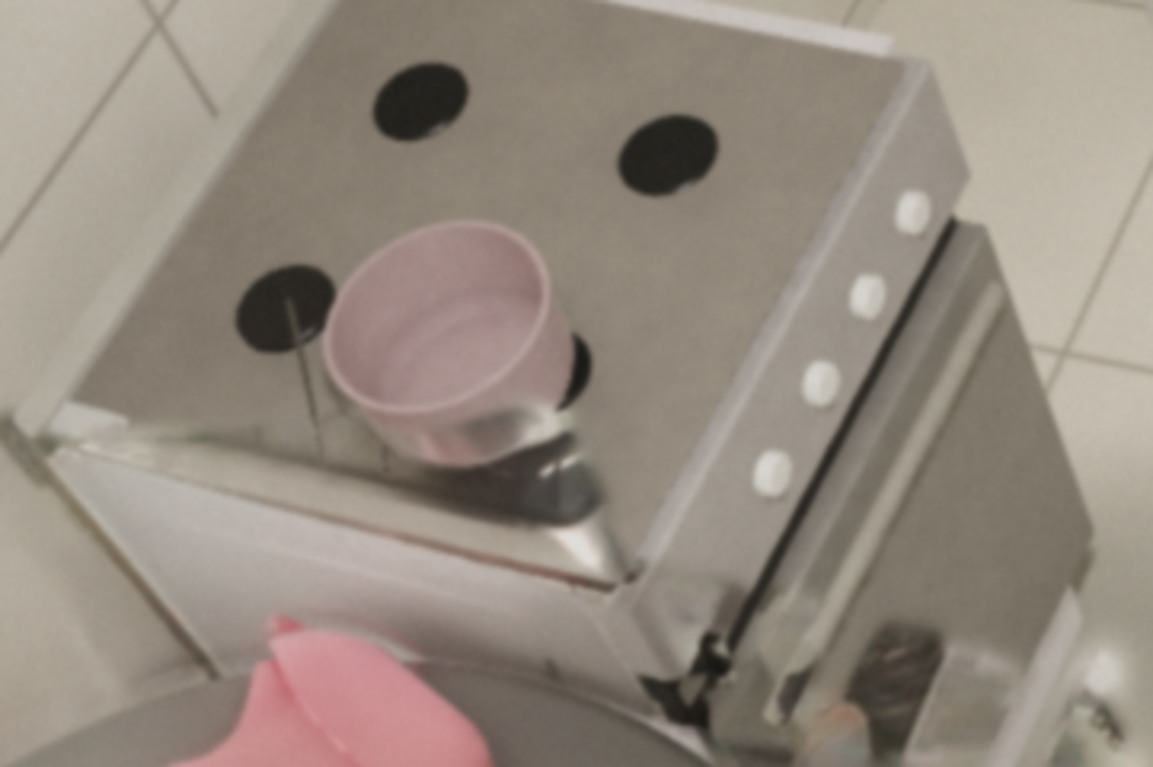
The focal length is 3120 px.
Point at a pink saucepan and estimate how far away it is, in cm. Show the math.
Position in the image: (426, 321)
Endpoints: (380, 250), (535, 434)
Apparent size = √((535 - 380)² + (434 - 250)²) = 241 px
Real size ≈ 17.1 cm
Distance = focal length · real size / apparent size = 3120 · 17.1 / 241 = 221.4 cm
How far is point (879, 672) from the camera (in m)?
2.434
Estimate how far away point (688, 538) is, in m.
2.118
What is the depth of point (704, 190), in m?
2.239
